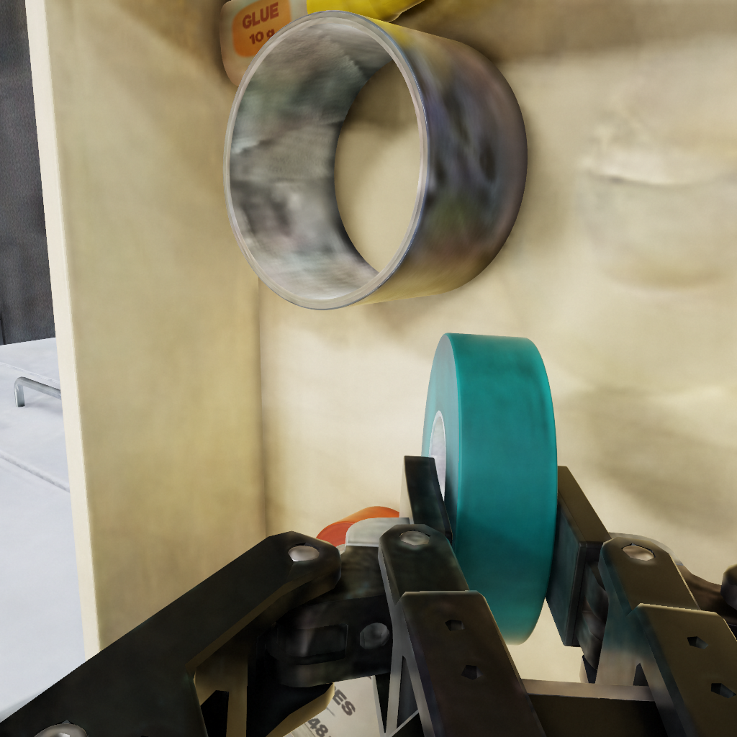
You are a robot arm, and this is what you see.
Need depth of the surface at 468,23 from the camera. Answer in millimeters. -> The picture puts the surface at 468,23 at a depth of 221 millimetres.
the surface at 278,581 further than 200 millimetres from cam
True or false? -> false
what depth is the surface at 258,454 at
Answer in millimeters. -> The estimated depth of the surface at 258,454 from the camera is 317 millimetres.
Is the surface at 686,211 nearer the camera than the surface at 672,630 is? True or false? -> false
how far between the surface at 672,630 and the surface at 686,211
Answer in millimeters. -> Between the surface at 672,630 and the surface at 686,211, the distance is 125 millimetres.
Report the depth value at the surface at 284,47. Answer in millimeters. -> From the viewpoint of this photo, the surface at 284,47 is 212 millimetres away.
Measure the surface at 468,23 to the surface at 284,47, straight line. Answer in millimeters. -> The actual distance between the surface at 468,23 and the surface at 284,47 is close to 55 millimetres.
